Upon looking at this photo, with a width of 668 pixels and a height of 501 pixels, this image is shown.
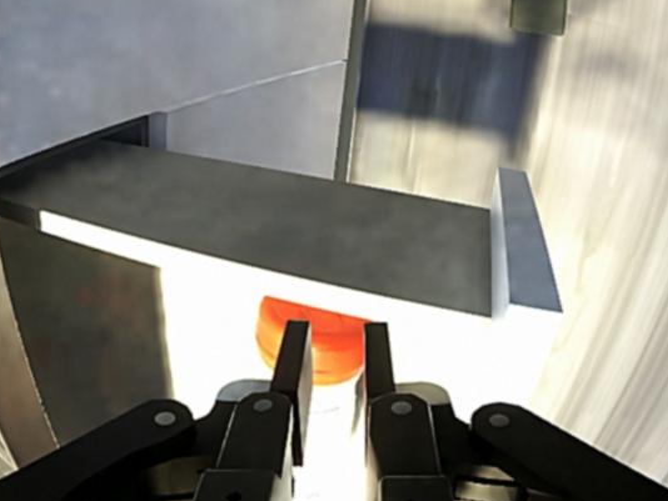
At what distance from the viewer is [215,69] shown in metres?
0.40

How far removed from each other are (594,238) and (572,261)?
71mm

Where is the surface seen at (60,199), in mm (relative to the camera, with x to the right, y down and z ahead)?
(-153, -26, 248)

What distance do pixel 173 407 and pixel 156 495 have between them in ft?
0.06

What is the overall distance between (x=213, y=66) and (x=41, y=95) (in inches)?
7.50

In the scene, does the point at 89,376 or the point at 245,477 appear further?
the point at 89,376

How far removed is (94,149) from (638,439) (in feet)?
4.61

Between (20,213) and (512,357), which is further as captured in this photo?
(20,213)

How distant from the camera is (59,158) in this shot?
0.31 meters

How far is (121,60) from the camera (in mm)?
280

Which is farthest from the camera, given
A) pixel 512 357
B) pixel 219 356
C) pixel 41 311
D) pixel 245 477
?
pixel 41 311

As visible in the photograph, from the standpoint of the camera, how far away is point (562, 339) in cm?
104.7

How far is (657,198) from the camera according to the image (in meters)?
0.86

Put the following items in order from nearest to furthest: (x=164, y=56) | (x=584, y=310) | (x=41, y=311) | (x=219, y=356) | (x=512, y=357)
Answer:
(x=512, y=357)
(x=164, y=56)
(x=219, y=356)
(x=41, y=311)
(x=584, y=310)

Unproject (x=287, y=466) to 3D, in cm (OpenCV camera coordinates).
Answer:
(-0.9, 4.0, 8.5)

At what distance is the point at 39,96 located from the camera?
0.22 metres

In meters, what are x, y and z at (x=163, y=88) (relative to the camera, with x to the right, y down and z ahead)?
(-0.125, -0.116, 0.332)

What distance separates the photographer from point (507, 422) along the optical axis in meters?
0.09

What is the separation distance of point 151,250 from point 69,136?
10.1cm

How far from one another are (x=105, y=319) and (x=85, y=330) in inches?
1.54

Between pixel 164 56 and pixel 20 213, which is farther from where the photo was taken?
pixel 164 56

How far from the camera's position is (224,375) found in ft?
1.33

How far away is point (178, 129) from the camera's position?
1.205ft
